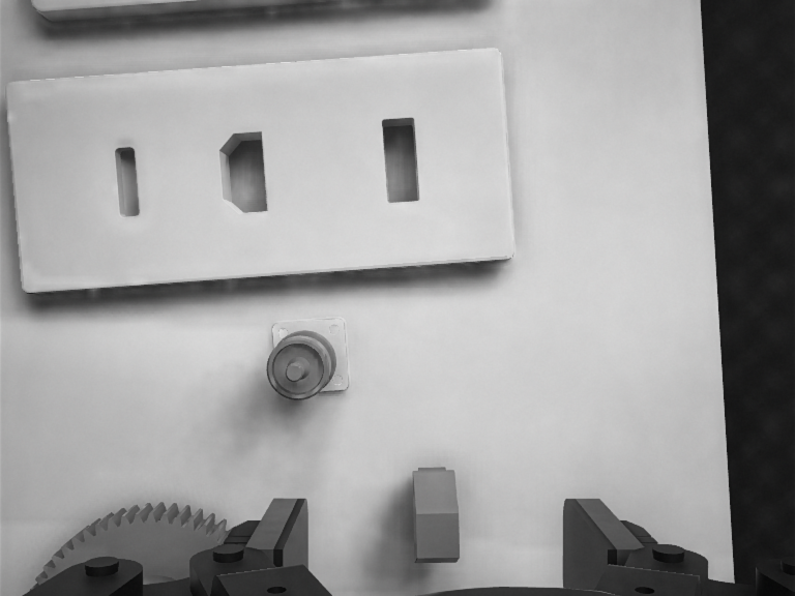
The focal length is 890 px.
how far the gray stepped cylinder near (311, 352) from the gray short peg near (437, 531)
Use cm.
About 4.8 centimeters.
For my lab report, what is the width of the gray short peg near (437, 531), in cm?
I'd put it at 1.0 centimeters.
